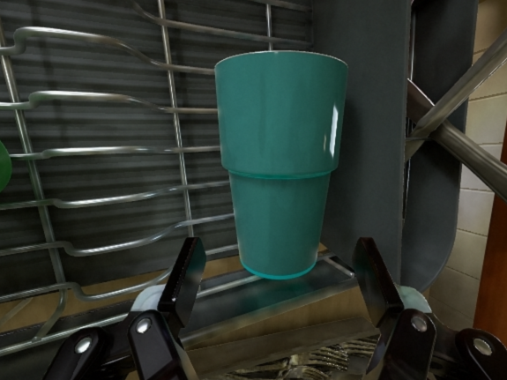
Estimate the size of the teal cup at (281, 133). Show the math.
Real size ≈ 13.8 cm
Opposite edges: (281, 50), (281, 279)
Apparent size = 279 − 50 = 229 px
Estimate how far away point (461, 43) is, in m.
0.131
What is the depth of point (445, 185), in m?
0.149
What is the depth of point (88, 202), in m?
0.125
